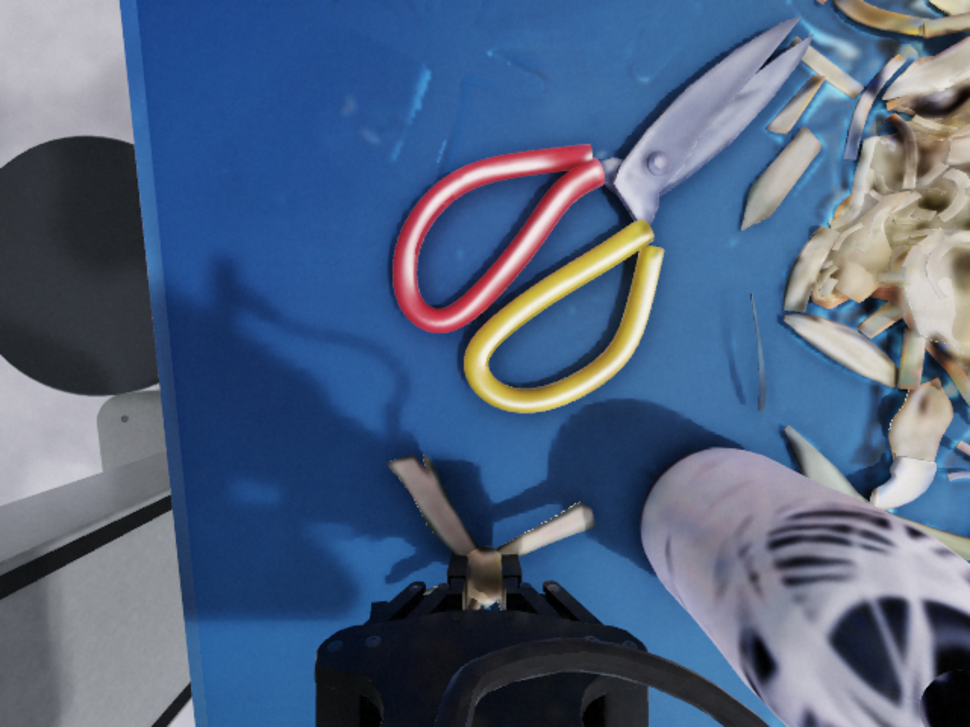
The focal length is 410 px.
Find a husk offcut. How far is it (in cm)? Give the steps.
Location: (760, 200)
Edges: (741, 228), (812, 133)
Span in pixels = sqrt((812 - 741)^2 + (228 - 133)^2) = 119 px
Actual span: about 5.2 cm
Depth = focal length * actual span / span in pixels = 410 * 5.2 / 119 = 17.9 cm
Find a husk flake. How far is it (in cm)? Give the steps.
Location: (929, 414)
Edges: (906, 455), (939, 378)
Span in pixels = sqrt((939 - 906)^2 + (455 - 378)^2) = 84 px
Actual span: about 3.9 cm
Depth = focal length * actual span / span in pixels = 410 * 3.9 / 84 = 19.0 cm
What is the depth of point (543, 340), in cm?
19.2
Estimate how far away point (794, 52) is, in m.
0.180
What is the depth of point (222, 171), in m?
0.189
